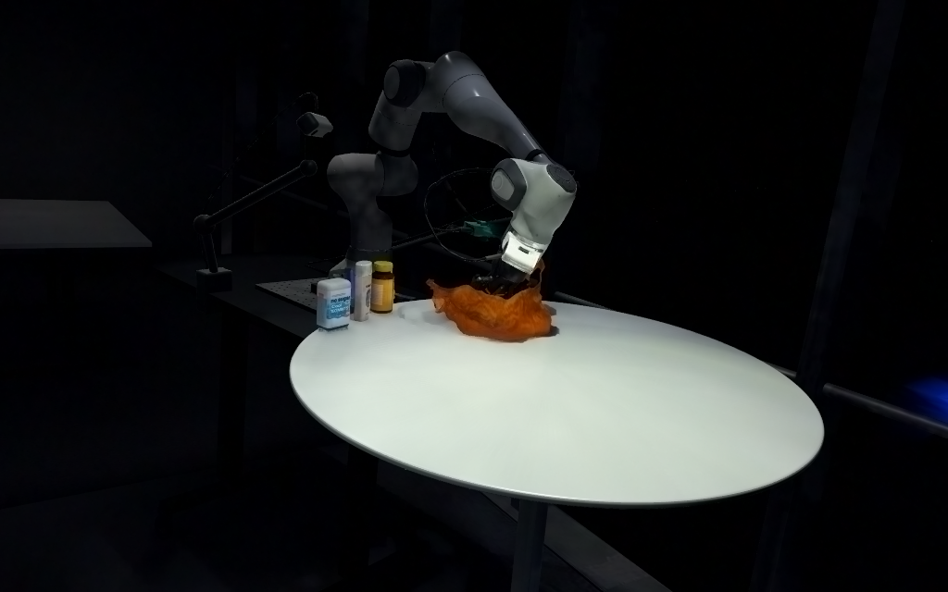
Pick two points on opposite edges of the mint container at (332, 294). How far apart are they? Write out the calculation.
Real size ≈ 10.0 cm
Edge pixels: (333, 278), (333, 330)
Size in the image = 330 − 278 = 52 px
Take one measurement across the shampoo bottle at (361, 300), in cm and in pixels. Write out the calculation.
Real size ≈ 9.4 cm
Edge pixels: (361, 321), (363, 276)
Size in the image = √((363 − 361)² + (321 − 276)²) = 45 px
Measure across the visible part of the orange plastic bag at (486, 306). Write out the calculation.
Real size ≈ 20.1 cm
Edge pixels: (445, 314), (541, 297)
Size in the image = √((541 − 445)² + (314 − 297)²) = 97 px
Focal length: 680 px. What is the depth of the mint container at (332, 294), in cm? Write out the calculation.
Depth = focal length × real size ÷ size in the image = 680 × 10.0 ÷ 52 = 130.8 cm
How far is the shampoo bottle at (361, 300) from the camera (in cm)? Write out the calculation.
Depth = focal length × real size ÷ size in the image = 680 × 9.4 ÷ 45 = 142.0 cm
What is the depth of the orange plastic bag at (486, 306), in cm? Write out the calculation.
Depth = focal length × real size ÷ size in the image = 680 × 20.1 ÷ 97 = 140.9 cm
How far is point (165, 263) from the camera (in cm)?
211.8
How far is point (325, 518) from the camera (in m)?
2.555
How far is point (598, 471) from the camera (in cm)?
86.7
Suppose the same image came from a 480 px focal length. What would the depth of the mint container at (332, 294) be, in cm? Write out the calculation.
Depth = focal length × real size ÷ size in the image = 480 × 10.0 ÷ 52 = 92.3 cm
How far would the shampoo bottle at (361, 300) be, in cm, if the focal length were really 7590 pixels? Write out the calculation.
Depth = focal length × real size ÷ size in the image = 7590 × 9.4 ÷ 45 = 1585.5 cm
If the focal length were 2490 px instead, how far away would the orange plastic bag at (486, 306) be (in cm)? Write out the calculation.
Depth = focal length × real size ÷ size in the image = 2490 × 20.1 ÷ 97 = 516.0 cm
